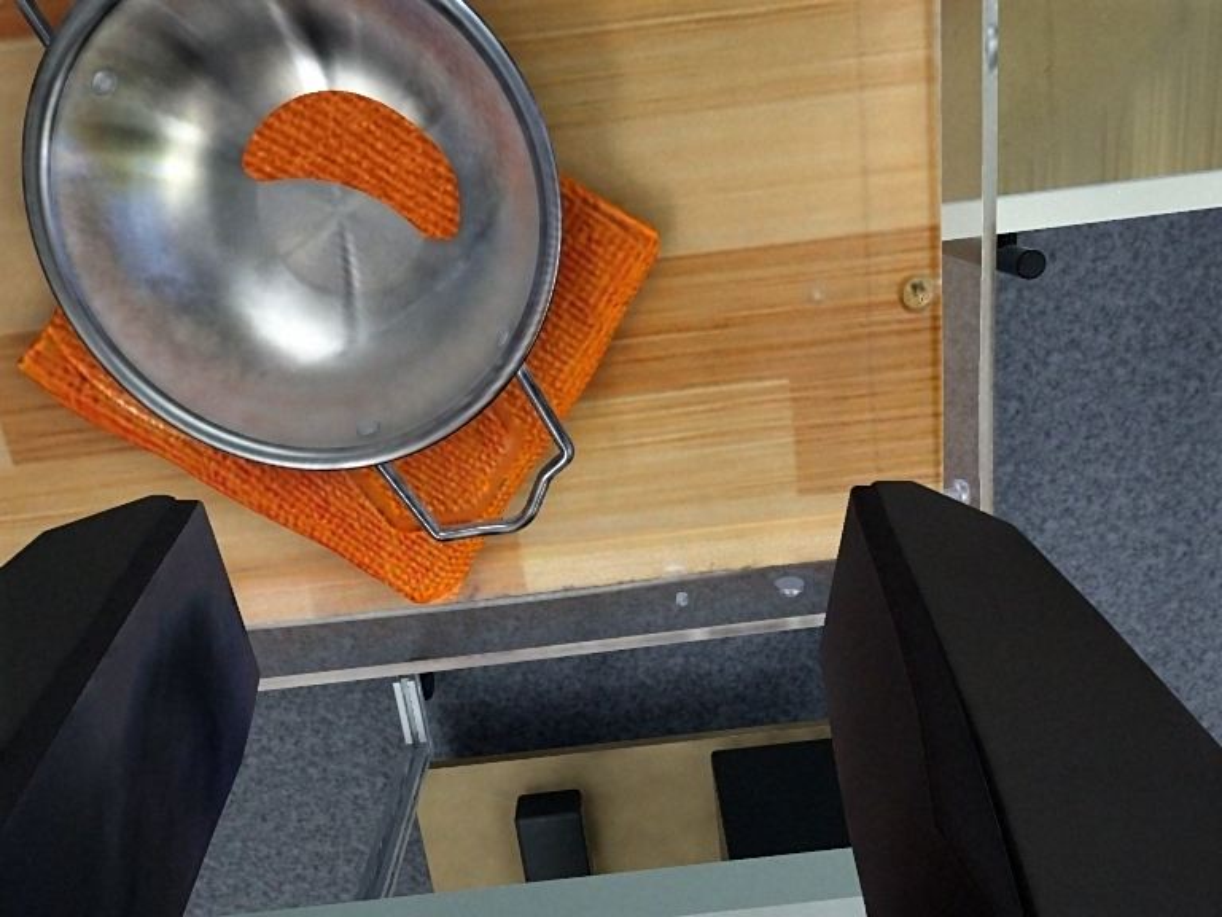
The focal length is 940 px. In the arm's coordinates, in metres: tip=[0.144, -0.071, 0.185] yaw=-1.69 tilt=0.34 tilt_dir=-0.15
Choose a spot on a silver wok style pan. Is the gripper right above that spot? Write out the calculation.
Silver wok style pan: at (217, 279)
Spot straight below the gripper: (576, 327)
Error right in the image ≈ -0.075 m
Error up in the image ≈ 0.011 m
Image right, in the arm's axes = (cos(yaw), sin(yaw)) = (cos(-1.69), sin(-1.69)) = (-0.119, -0.993)
Image up, in the arm's axes = (-sin(yaw), cos(yaw)) = (0.993, -0.119)
Move = error right · image right + error up · image up = -0.075 · (-0.119, -0.993) + 0.011 · (0.993, -0.119) = (0.020, 0.073) m
Goal = tip + move = (0.144, -0.071) + (0.020, 0.073) = (0.164, 0.002) m
Length of the move = √(0.020² + 0.073²) = 0.076 m
Lined up (within 0.02 m)? 0.076 ≥ 0.02, so no
